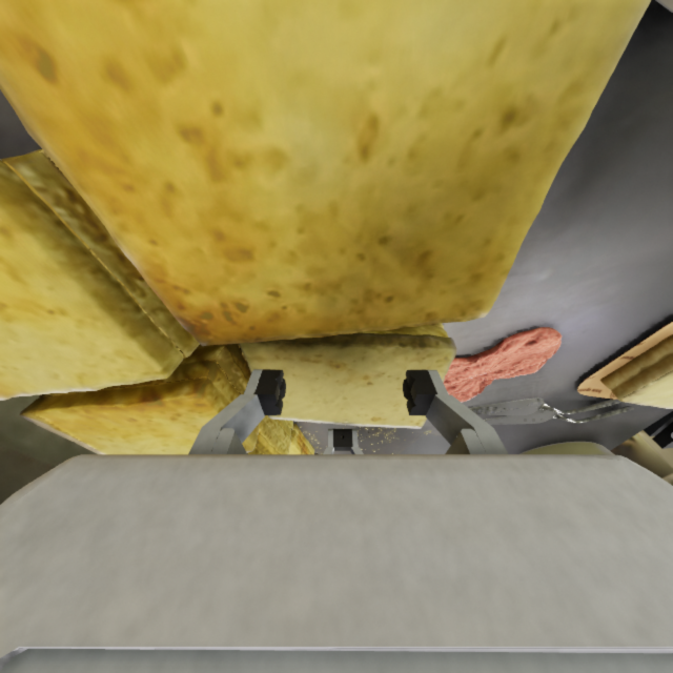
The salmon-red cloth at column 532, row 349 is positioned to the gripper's right.
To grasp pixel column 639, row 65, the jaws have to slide right.
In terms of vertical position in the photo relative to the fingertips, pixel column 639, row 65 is further up.
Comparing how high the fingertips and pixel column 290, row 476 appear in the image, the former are higher.
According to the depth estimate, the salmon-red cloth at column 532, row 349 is 282 millimeters from the camera.
